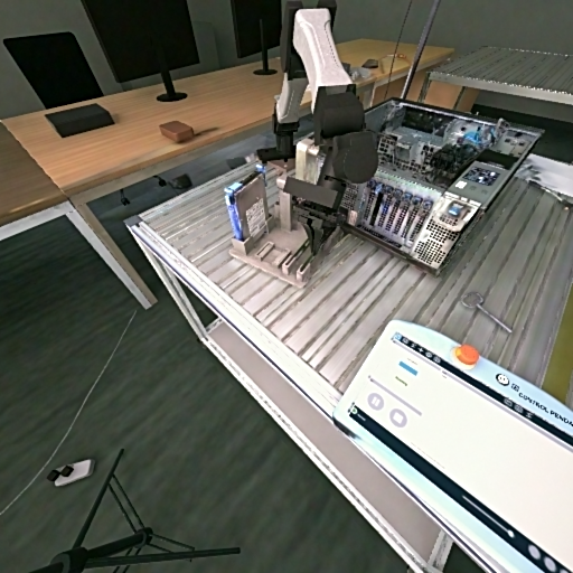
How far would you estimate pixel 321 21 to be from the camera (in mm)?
437

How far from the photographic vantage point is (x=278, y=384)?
1.07 meters

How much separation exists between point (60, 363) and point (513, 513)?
5.829ft

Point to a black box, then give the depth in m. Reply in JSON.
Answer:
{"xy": [72, 118], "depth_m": 1.232}

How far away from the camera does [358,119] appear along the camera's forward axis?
406mm

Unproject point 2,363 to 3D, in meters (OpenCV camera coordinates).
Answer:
(-1.503, 0.406, 1.303)

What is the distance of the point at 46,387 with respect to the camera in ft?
4.00

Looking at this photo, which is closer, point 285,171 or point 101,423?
point 285,171

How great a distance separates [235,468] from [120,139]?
1.60 metres

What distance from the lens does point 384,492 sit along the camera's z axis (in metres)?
0.84

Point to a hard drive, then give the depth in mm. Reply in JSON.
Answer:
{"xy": [244, 212], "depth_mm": 524}

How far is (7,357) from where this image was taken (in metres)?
1.32

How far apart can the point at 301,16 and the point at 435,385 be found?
66.3 cm

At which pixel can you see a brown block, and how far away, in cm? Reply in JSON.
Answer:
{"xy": [185, 133], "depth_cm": 116.7}

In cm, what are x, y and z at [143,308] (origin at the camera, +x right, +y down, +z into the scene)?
(-87.4, 13.4, 150.6)

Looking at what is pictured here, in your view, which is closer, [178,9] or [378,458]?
[378,458]

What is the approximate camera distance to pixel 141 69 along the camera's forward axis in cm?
143.4

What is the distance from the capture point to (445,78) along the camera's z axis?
1623 millimetres

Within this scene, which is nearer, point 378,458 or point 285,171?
point 378,458

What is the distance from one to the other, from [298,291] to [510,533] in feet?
1.41
